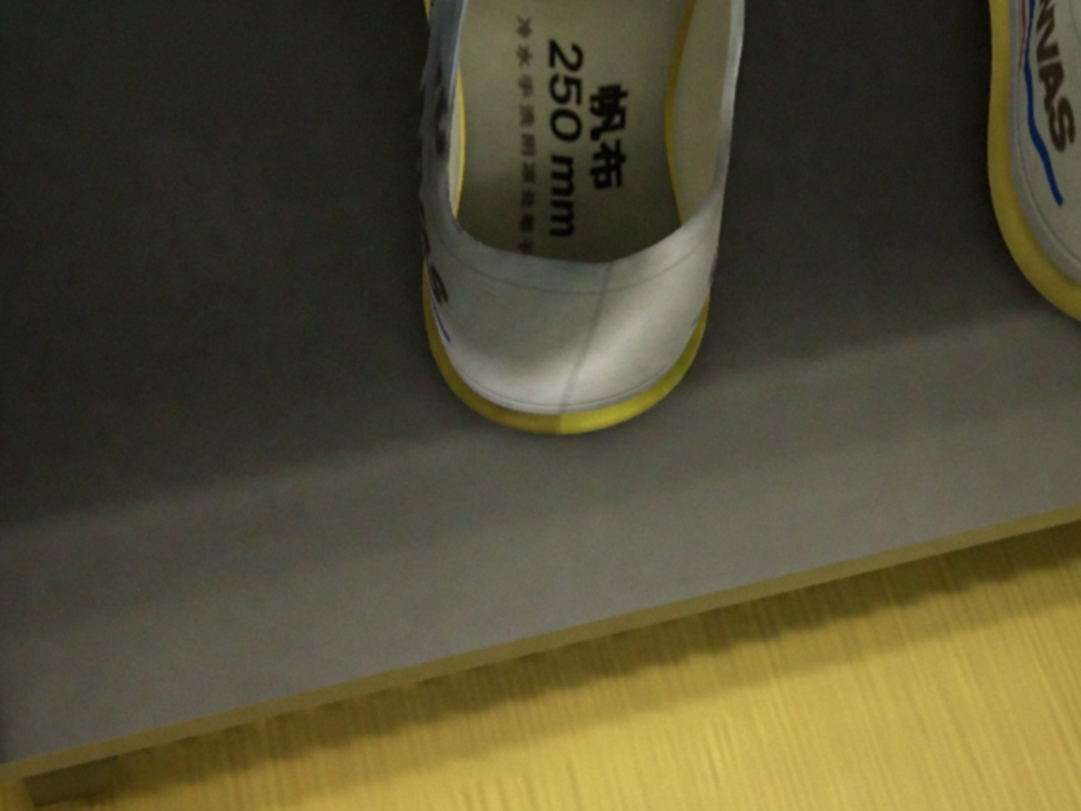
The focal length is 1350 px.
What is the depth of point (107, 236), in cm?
32.5
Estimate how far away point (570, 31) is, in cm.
34.1
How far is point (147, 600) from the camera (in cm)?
29.3
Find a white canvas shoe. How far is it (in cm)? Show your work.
Location: (608, 281)
Endpoints: (418, 181), (726, 181)
Span in the image = 726 − 418 = 308 px
Real span ≈ 6.6 cm
Distance from the camera = focal length × real span ÷ span in the image = 1350 × 6.6 ÷ 308 = 28.9 cm
